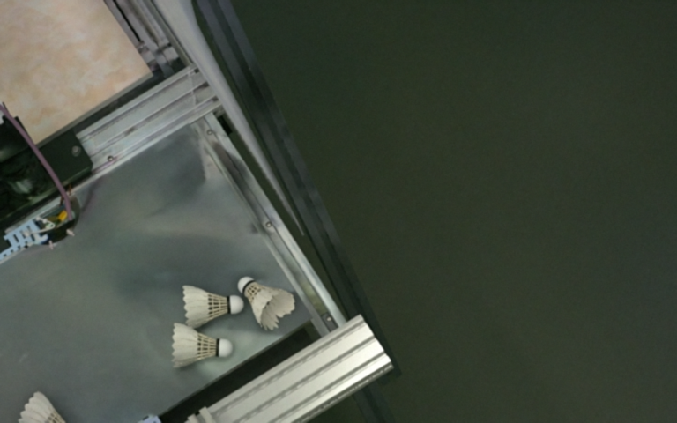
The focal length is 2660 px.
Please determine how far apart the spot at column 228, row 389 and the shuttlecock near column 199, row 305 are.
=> 14 centimetres
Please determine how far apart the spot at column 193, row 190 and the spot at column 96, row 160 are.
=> 17 centimetres
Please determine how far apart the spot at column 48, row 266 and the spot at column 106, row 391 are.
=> 23 centimetres
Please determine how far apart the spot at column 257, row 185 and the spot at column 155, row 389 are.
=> 35 centimetres
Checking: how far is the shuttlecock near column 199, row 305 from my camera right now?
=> 390 centimetres
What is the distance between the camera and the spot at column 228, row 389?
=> 395 centimetres
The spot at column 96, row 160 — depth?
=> 409 centimetres
